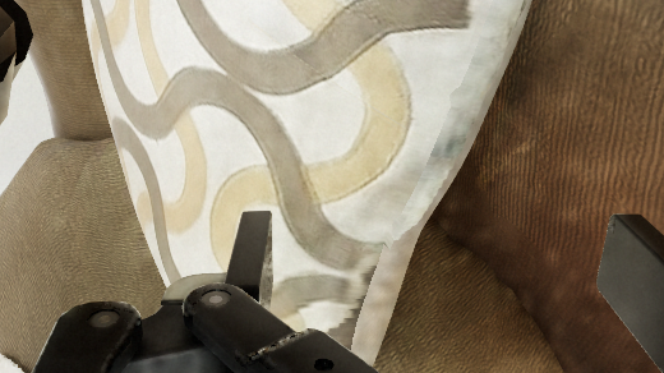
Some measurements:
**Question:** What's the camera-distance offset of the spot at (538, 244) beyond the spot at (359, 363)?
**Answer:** 0.300 meters

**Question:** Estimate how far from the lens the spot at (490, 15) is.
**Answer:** 0.262 meters

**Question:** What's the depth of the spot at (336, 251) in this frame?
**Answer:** 0.326 meters

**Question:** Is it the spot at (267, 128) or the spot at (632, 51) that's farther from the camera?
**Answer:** the spot at (267, 128)

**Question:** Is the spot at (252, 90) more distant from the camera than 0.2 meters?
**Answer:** yes

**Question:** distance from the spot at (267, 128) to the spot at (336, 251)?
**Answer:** 0.072 meters

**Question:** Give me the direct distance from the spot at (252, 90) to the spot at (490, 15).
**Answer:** 0.116 meters

